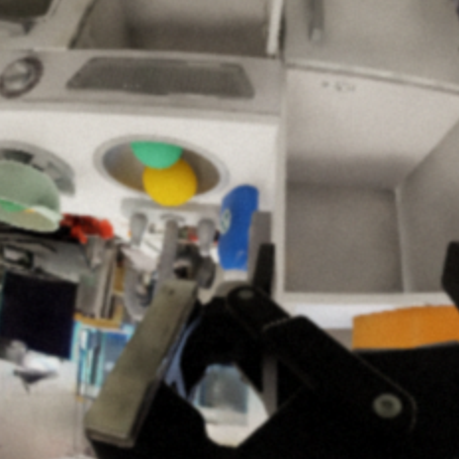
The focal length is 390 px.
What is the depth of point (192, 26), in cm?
56.6
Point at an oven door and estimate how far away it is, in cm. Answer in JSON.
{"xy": [38, 18], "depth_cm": 38.4}
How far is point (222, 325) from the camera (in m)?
0.104
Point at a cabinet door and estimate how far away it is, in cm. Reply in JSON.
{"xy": [388, 22], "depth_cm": 44.8}
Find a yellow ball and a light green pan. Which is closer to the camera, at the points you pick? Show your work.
Yellow ball: at (181, 188), depth ~ 45.4 cm
Light green pan: at (28, 181), depth ~ 34.5 cm
Comparison: 34.5 < 45.4
Closer to the camera: light green pan
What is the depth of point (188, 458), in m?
0.060
